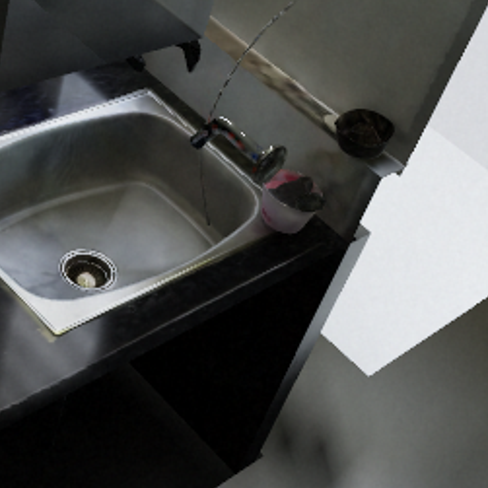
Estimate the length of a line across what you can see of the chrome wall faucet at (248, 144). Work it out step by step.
Physical size: about 12.6 cm
Endpoints: (219, 116), (277, 172)
Size in pixels = sqrt((277 - 219)^2 + (172 - 116)^2) = 81 px
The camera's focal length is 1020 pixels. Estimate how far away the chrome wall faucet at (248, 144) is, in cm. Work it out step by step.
Distance from the camera = focal length * physical size / size in pixels = 1020 * 12.6 / 81 = 158.7 cm
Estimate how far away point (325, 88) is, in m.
1.95
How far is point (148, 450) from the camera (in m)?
2.49
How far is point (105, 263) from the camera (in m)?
2.06
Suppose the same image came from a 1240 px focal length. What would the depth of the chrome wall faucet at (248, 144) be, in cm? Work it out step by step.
Distance from the camera = focal length * physical size / size in pixels = 1240 * 12.6 / 81 = 192.9 cm
